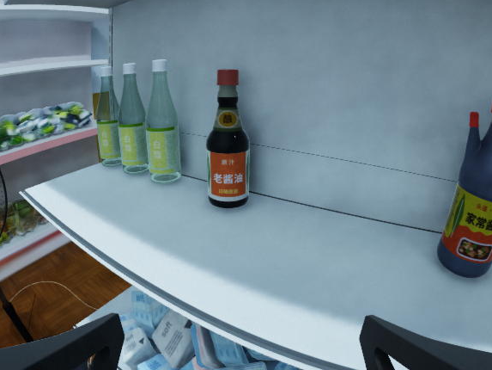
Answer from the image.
Measured left/right from the fingertips, the dark jug at x=479, y=225 sits 27 centimeters right.
Using the gripper's own axes, the move from the fingertips to the dark soy bottle at x=221, y=166 is 3 centimeters left, 1 centimeter up and 33 centimeters forward.
The forward offset of the spot at x=485, y=96 from the gripper's fingertips along the tool axis is 20 centimeters.
